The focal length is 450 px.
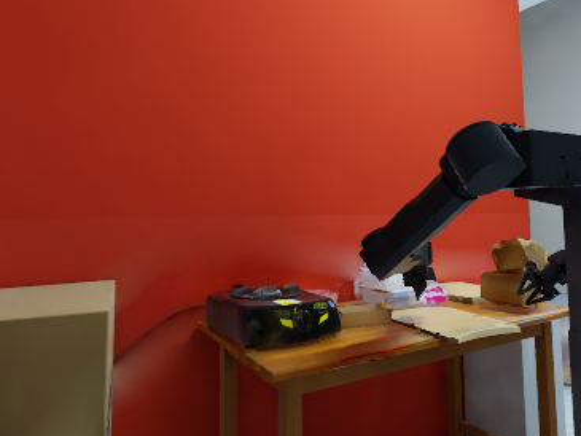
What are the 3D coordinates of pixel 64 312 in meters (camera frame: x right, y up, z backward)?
(-0.451, -0.186, -0.989)

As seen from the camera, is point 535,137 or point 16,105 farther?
point 16,105

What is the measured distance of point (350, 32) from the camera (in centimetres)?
189.9

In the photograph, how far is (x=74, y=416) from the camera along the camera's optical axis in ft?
3.224

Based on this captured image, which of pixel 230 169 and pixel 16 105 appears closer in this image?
pixel 16 105

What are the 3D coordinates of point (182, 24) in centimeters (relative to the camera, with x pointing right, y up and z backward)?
(-37.4, 68.2, -157.7)

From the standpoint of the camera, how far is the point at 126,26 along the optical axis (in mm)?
1497

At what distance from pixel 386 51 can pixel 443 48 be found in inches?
14.89

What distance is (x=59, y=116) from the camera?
55.89 inches

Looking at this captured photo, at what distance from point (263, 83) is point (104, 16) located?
571 mm

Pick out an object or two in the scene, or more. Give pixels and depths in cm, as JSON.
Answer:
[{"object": "flat cardboard sheet", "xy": [449, 323], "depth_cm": 137.3}, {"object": "folded cardboard box", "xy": [514, 249], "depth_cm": 166.8}, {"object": "black gas stove", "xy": [306, 317], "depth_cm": 126.8}]

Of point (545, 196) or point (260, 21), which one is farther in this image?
point (260, 21)

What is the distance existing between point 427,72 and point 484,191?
138.5 centimetres

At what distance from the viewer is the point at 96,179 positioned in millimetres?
1467

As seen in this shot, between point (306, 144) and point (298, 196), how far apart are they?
21.4 centimetres

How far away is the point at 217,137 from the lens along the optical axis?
1.638 m

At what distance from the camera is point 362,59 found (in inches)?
75.78

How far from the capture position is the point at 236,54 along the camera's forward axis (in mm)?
1667
